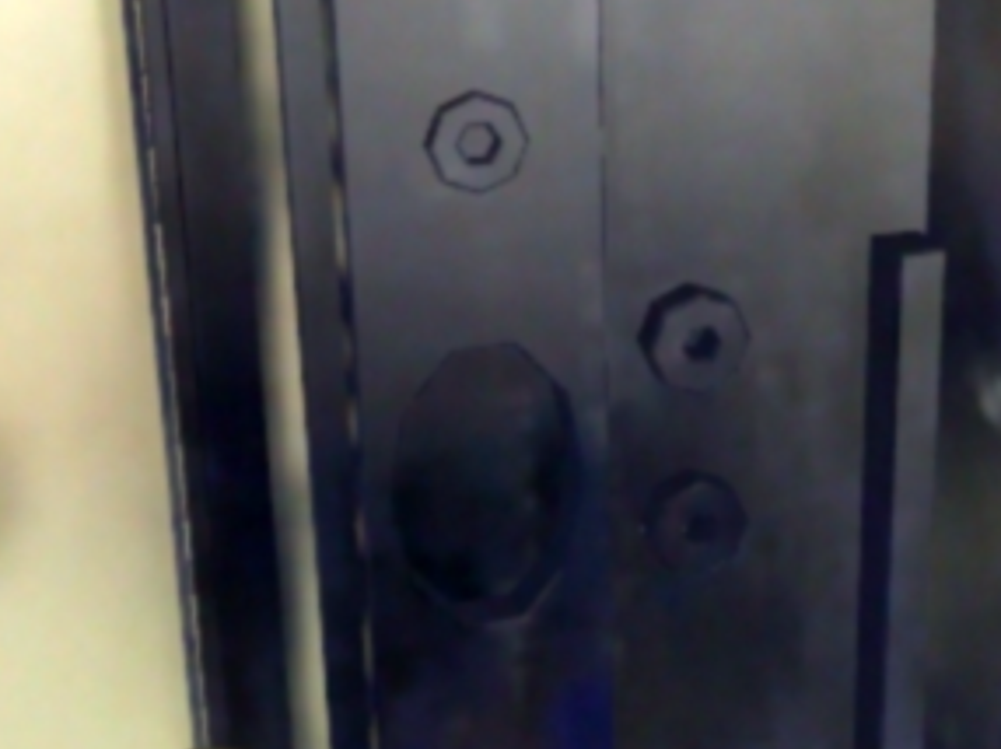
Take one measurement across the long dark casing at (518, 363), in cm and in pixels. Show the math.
Actual size ~ 5.1 cm
Edge pixels: (262, 366), (941, 359)
Apparent size = sqrt((941 - 262)**2 + (366 - 359)**2) = 679 px
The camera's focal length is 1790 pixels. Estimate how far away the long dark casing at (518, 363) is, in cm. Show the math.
Depth = focal length * actual size / apparent size = 1790 * 5.1 / 679 = 13.4 cm
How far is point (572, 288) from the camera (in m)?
0.125
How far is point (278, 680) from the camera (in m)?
0.161
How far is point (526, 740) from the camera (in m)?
0.135
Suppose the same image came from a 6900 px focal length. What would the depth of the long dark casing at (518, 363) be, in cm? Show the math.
Depth = focal length * actual size / apparent size = 6900 * 5.1 / 679 = 51.8 cm
